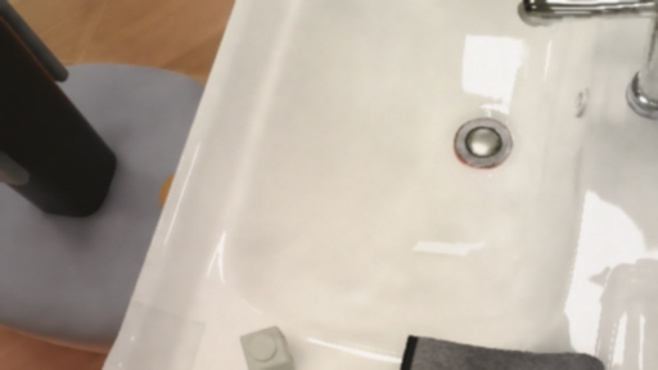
Find the distance between point (501, 288) and the camera.
28.0 inches
What is the Euclidean distance between the drain plug near (486, 136) and point (221, 184)?
12.0 inches
How far off is the drain plug near (486, 136) from whoever took this picture?
32.3 inches
Length of the straight line joining point (71, 90) and point (501, 288)?
41.9 inches
I want to know how far point (193, 306) is from point (229, 238).
2.7 inches
Depth comparison between point (17, 261) and point (193, 306): which is farther?
point (17, 261)
Is the distance from the camera to point (221, 184) greater than the distance to point (71, 90)?
no
Compute the depth of point (413, 260) in camera coordinates.
29.7 inches
